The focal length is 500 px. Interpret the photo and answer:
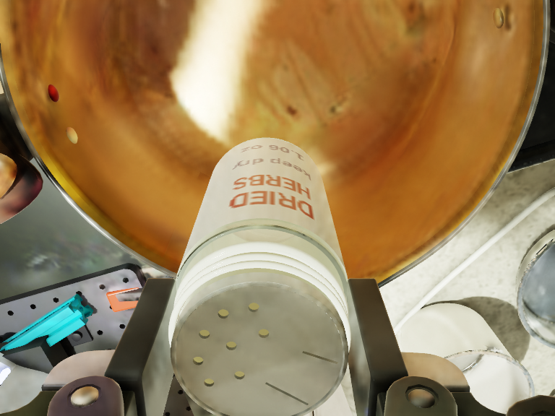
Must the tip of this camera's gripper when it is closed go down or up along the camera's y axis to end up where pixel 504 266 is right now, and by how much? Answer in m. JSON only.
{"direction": "down", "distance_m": 0.028}

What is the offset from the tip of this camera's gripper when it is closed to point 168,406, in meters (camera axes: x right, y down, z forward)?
(-0.120, 0.200, 0.438)

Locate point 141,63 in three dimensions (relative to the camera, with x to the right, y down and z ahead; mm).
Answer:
(-92, -97, 339)

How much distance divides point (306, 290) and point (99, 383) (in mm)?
43

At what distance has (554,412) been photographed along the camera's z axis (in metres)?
0.081

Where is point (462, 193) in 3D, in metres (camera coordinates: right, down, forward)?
(0.088, -0.007, 0.239)

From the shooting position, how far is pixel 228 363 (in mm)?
112

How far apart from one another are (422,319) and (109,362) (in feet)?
1.324

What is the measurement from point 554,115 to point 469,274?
0.162 metres

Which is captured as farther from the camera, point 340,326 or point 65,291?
point 65,291

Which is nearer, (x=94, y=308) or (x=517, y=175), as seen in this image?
(x=517, y=175)

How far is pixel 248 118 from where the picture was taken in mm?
351

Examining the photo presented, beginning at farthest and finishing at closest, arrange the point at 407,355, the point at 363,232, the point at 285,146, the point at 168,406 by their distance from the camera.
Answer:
the point at 168,406 > the point at 363,232 > the point at 285,146 > the point at 407,355

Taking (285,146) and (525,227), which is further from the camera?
(525,227)

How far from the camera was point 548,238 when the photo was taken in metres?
0.433

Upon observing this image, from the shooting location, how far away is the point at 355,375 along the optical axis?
11.4 cm

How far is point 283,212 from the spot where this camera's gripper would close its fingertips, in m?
0.026

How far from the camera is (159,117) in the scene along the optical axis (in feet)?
1.153

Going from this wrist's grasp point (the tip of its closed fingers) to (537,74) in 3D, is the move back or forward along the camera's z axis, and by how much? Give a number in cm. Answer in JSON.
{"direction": "forward", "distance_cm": 7.7}

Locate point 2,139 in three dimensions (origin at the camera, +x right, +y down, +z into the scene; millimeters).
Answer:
(-117, -29, 214)

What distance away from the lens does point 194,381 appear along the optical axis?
0.114 meters

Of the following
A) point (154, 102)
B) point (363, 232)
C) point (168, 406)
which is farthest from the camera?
point (168, 406)

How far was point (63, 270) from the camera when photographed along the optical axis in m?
0.518

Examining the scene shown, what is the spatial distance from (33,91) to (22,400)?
0.369 m

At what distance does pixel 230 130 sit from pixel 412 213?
148mm

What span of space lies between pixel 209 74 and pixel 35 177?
0.155 m

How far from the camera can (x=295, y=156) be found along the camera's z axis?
0.181 meters
